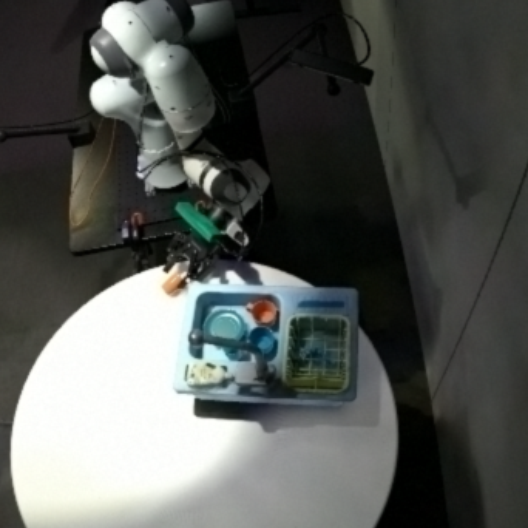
Input: I'm about to grab the yellow green basket. How wide is it in centimeters? Round it. Say it as you would aloud.
Output: fourteen centimetres
Input: What depth does the camera see the yellow green basket at in centimeters? Round it. Say it as you would aloud.
Output: one hundred twenty-seven centimetres
Input: Tell me the distance between the camera and the blue toy sink at 199,298. Measure in centimeters. Round it. Say it as you would aloud.
Output: one hundred forty-one centimetres
